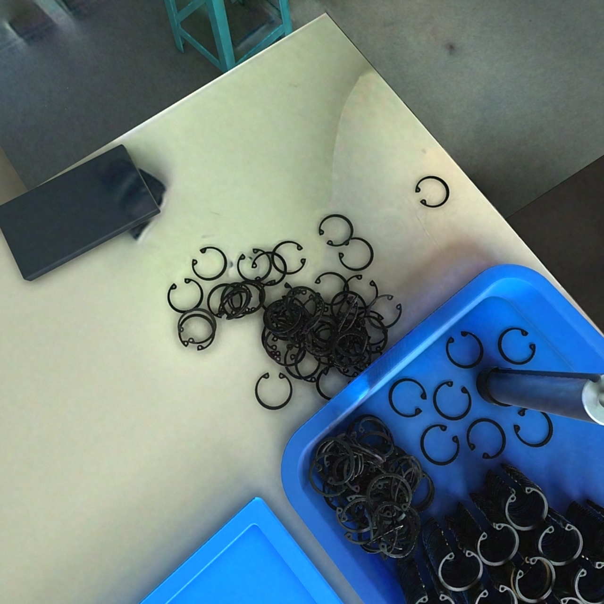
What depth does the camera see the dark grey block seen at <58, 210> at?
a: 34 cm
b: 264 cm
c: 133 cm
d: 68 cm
a
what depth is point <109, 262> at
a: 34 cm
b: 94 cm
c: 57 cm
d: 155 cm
a
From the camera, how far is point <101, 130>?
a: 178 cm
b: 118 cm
b
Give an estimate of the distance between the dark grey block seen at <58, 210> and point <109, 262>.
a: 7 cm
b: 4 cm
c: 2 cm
a
